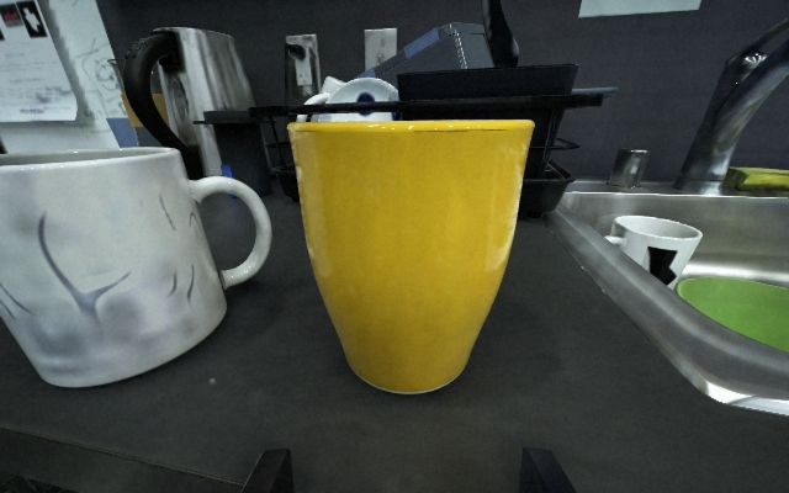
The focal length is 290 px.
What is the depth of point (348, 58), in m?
0.581
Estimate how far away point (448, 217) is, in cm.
7.9
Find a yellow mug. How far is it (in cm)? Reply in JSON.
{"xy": [369, 200], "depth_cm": 7.8}
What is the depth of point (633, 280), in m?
0.200
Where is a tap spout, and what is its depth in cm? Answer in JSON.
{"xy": [755, 91], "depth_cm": 35.8}
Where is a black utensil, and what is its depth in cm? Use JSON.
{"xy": [501, 41], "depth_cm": 26.7}
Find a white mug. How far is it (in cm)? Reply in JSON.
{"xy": [94, 226], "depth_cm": 10.9}
